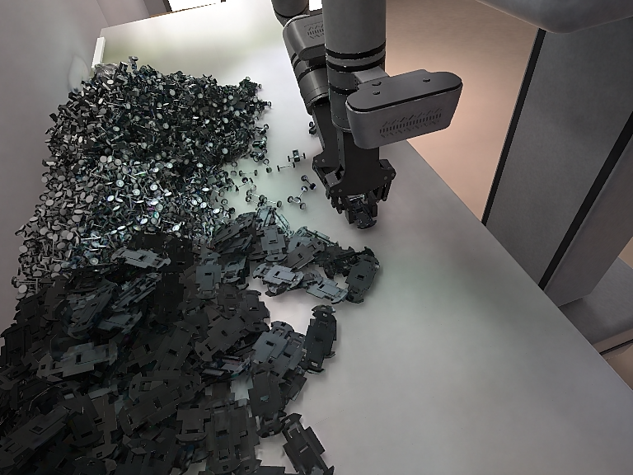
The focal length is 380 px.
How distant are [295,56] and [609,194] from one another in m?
0.517

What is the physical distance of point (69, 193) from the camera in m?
0.520

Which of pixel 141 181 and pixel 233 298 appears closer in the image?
pixel 233 298

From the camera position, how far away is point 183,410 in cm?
35.7

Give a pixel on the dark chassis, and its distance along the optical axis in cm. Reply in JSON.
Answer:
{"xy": [364, 284], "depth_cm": 44.5}

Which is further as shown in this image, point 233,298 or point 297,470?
point 233,298

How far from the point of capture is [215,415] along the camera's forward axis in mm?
354

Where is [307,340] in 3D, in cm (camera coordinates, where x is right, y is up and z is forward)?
(-0.9, -10.7, 39.1)

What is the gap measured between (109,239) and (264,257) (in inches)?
7.90

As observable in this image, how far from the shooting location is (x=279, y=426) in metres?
0.346

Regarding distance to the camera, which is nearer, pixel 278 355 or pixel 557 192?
pixel 278 355

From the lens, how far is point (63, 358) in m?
0.362

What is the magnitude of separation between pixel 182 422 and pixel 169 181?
367mm

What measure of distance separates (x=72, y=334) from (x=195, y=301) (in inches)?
4.74

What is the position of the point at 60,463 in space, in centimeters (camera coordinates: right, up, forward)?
(-21.2, -18.7, 31.3)

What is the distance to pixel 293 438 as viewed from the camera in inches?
13.49

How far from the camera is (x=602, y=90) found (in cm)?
52.7

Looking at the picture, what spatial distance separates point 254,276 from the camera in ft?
1.507
